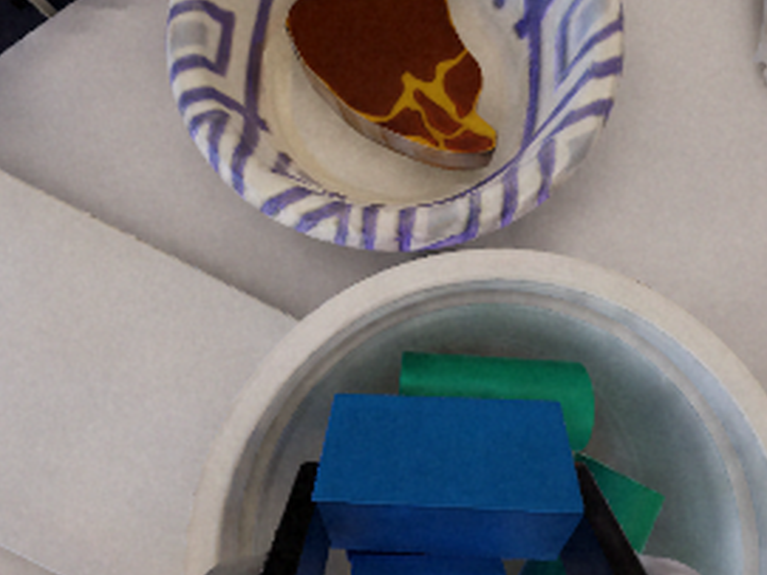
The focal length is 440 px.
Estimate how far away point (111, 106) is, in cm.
18.2
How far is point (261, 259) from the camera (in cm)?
17.6
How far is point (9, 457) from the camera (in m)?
0.16
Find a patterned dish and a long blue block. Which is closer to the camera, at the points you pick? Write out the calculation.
Patterned dish: pixel (222, 9), depth ≈ 15.3 cm
Long blue block: pixel (428, 505), depth ≈ 9.5 cm
Depths: 9.5 < 15.3
Closer: long blue block
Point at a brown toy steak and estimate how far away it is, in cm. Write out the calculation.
Location: (366, 46)
Edges: (328, 102), (472, 54)
Apparent size = √((472 − 328)² + (102 − 54)²) = 152 px
Actual size ≈ 5.6 cm
Distance from the camera = focal length × actual size ÷ apparent size = 440 × 5.6 ÷ 152 = 16.2 cm
